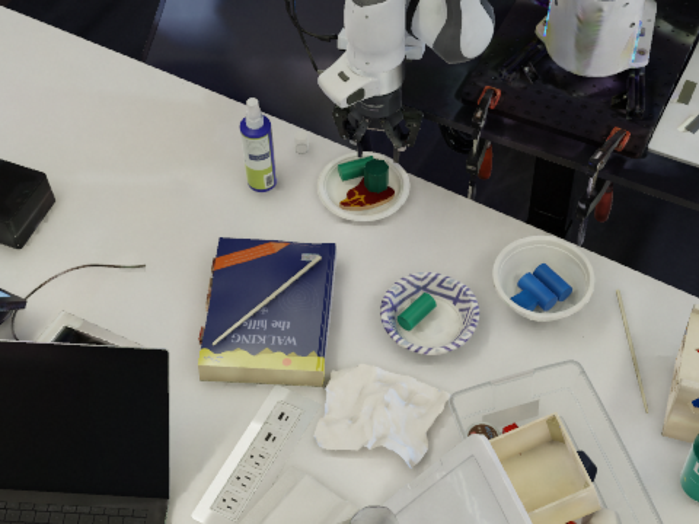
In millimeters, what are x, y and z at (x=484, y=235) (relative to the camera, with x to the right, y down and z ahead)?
(218, -44, 2036)

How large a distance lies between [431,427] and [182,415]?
36.3 centimetres

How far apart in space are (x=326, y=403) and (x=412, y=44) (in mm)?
563

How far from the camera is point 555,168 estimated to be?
2.08 meters

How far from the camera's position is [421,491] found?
168.4cm

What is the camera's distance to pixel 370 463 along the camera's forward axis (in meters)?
1.79

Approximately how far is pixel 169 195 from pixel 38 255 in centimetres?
23.4

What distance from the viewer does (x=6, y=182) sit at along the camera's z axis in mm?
2034

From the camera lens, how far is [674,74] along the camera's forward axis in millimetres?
2025

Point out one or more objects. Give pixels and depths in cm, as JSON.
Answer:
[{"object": "green block", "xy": [373, 168], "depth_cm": 205.9}, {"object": "blue book", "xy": [297, 341], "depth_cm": 186.4}, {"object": "blue spray bottle", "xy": [261, 156], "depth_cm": 202.9}, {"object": "blue patterned paper bowl", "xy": [462, 315], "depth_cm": 192.8}, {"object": "wooden shape sorter cube", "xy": [688, 380], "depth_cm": 169.3}]

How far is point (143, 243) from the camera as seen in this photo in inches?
80.29

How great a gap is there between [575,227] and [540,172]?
0.94 m

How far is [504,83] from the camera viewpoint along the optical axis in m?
2.02

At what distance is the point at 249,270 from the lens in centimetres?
194.8

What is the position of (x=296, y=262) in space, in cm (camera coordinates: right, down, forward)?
(-8.2, 0.1, 195.6)

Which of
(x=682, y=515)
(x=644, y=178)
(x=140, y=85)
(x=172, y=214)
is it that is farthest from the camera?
(x=140, y=85)

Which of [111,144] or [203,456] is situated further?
[111,144]

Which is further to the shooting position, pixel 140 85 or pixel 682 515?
pixel 140 85
